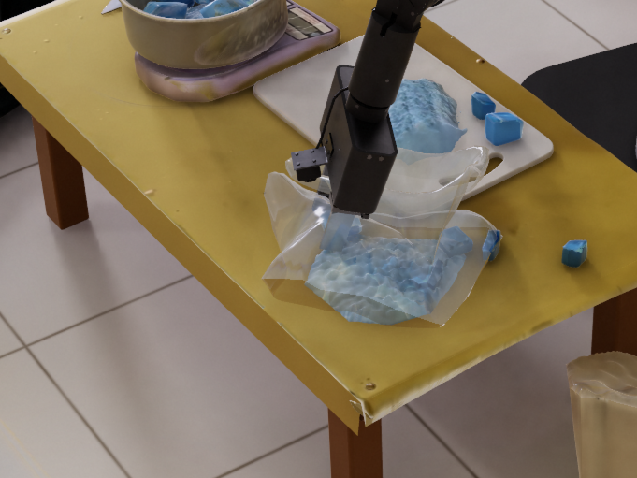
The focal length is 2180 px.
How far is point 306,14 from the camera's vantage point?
2.503 meters

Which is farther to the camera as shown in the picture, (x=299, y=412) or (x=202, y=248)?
(x=299, y=412)

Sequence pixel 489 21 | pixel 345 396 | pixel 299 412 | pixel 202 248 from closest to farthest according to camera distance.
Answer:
1. pixel 345 396
2. pixel 202 248
3. pixel 299 412
4. pixel 489 21

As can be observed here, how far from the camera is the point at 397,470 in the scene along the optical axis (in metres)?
2.302

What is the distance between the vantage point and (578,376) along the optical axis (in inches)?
84.55

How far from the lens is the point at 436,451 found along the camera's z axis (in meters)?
2.321

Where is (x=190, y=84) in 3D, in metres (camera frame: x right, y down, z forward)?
(-0.141, -0.170, 2.392)

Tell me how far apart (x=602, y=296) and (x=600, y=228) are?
10.1 centimetres

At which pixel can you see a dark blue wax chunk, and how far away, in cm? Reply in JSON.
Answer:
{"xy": [487, 105], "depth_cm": 234.0}

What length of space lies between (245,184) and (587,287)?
1.272 feet

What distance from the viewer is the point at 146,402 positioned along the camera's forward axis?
7.862 ft

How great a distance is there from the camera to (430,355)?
6.817 ft

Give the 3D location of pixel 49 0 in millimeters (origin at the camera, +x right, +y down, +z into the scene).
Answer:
(-354, -314, 2866)

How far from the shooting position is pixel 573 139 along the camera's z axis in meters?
2.333

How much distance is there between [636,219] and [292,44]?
18.08 inches

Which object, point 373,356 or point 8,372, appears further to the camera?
point 8,372

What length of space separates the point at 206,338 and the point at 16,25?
431 mm

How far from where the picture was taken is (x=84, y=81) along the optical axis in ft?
8.038
